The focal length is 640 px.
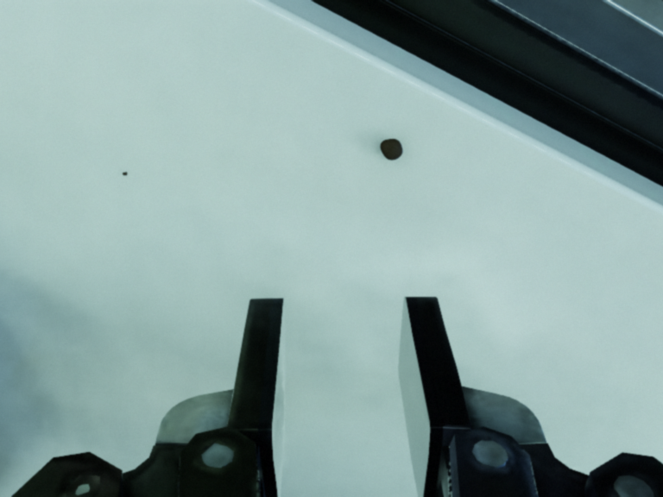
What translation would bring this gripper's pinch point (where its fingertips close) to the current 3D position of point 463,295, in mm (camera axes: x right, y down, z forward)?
(40, -4, 68)

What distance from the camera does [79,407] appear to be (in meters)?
0.22

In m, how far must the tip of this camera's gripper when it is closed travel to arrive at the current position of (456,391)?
0.04

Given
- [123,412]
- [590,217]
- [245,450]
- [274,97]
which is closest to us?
[245,450]

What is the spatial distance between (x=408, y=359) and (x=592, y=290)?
0.11 meters

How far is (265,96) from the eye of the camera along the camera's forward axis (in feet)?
0.56

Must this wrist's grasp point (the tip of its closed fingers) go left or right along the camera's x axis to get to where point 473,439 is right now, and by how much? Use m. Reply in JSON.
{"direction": "right", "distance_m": 0.019}

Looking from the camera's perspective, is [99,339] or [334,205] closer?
[334,205]

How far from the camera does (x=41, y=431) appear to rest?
0.23 meters

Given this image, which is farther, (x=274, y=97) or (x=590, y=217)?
(x=590, y=217)

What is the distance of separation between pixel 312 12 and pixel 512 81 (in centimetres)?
8.7

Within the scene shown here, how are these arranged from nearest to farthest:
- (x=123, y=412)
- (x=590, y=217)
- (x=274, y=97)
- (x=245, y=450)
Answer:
(x=245, y=450) < (x=274, y=97) < (x=590, y=217) < (x=123, y=412)

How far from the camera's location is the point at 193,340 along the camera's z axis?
0.688 ft

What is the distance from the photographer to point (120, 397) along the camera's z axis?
0.724 feet

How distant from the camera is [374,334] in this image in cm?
21.2

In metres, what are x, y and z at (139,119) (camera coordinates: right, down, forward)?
(-0.052, -0.035, 0.172)

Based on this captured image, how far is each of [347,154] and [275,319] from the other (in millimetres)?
70

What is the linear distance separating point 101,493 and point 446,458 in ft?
0.17

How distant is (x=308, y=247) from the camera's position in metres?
0.19

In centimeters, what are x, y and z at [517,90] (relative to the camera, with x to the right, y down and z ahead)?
(6.6, -5.7, 23.0)

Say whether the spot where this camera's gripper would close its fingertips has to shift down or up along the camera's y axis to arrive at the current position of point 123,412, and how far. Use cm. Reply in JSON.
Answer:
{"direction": "down", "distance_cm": 3.9}

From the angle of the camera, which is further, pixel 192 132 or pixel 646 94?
pixel 646 94

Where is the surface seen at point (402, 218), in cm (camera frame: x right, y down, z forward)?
(2.1, -0.9, 19.1)

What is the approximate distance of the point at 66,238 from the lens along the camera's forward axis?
189 mm

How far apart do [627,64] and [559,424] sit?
0.13m

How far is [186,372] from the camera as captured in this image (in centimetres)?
21.6

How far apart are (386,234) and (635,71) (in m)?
0.11
